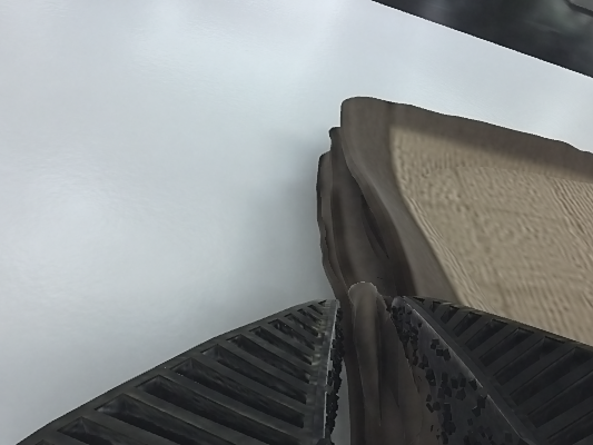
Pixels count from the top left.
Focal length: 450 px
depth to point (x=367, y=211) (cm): 12.2
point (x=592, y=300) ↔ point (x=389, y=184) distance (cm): 5.8
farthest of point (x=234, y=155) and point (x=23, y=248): point (x=234, y=155)
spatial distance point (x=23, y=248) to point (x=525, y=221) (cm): 13.4
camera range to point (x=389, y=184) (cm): 12.5
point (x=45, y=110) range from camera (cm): 15.4
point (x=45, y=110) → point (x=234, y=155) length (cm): 6.4
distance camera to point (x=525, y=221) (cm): 12.6
